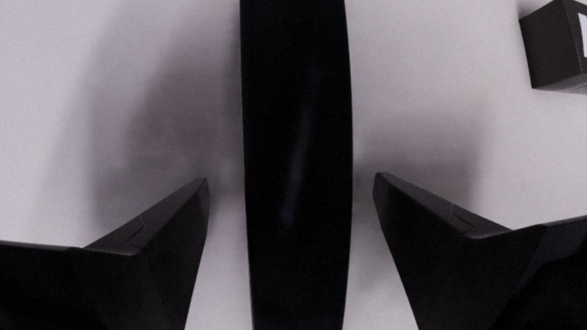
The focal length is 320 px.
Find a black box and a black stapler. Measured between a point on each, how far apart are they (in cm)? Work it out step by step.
Black box: pixel (567, 51), depth ≈ 9.3 cm
Black stapler: pixel (293, 54), depth ≈ 7.8 cm
Gap across the image ≈ 13.5 cm
Depth gap = 9.3 − 7.8 = 1.5 cm
Total distance = √(gap across the image² + depth gap²) = √(13.5² + 1.5²) = 13.6 cm
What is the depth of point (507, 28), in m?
0.124
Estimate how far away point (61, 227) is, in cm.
13.7
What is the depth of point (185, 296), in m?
0.085
